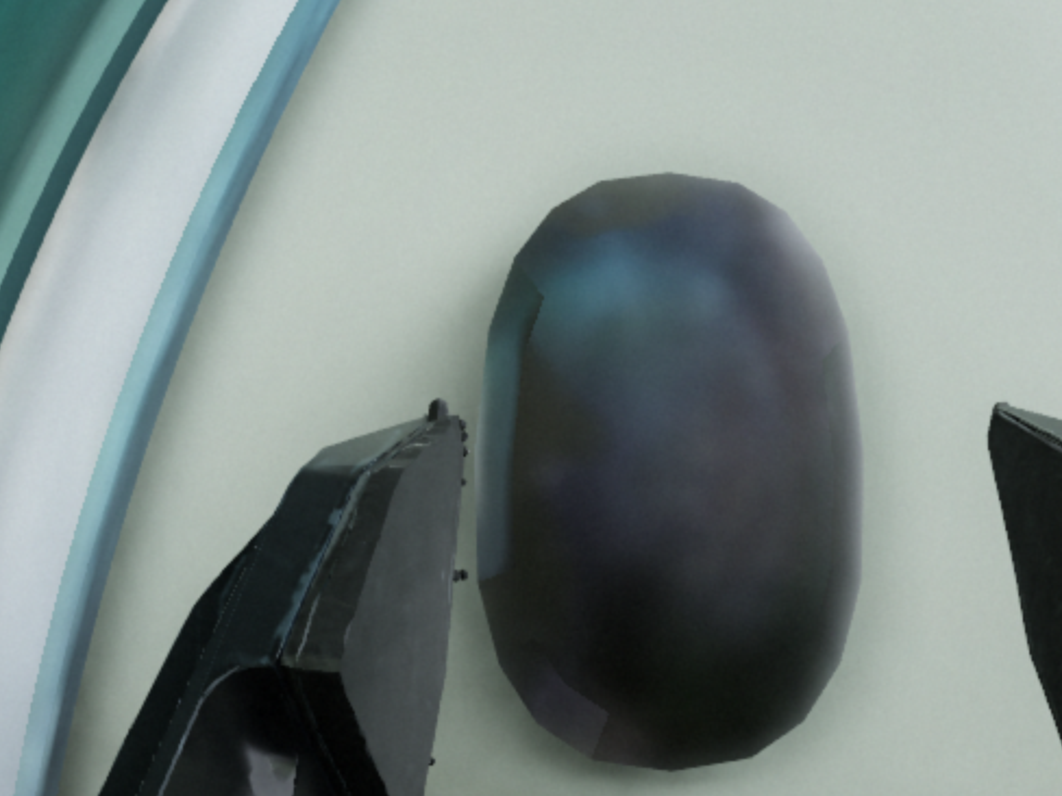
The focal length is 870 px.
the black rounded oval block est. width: 6.1 cm
